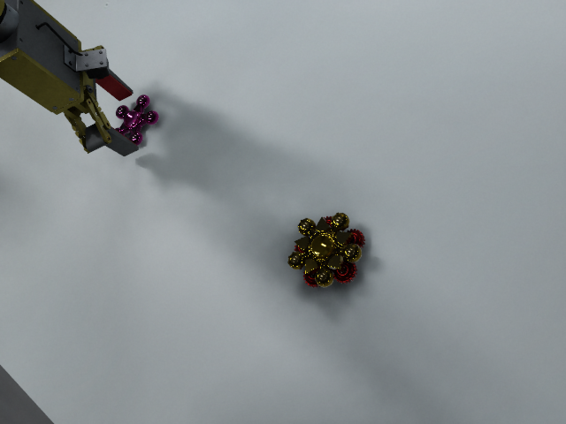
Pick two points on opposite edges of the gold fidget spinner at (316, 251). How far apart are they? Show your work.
Physical size ≈ 6.7 cm
Edge pixels: (288, 263), (351, 238)
Size in the image = sqrt((351 - 288)^2 + (263 - 238)^2) = 68 px
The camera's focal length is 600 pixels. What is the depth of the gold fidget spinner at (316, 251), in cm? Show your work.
Depth = focal length * physical size / size in the image = 600 * 6.7 / 68 = 59.1 cm
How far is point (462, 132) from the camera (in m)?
0.585
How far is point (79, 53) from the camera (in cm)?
67.1
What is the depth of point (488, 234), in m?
0.539
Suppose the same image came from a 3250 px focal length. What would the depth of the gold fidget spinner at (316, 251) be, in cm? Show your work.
Depth = focal length * physical size / size in the image = 3250 * 6.7 / 68 = 320.2 cm
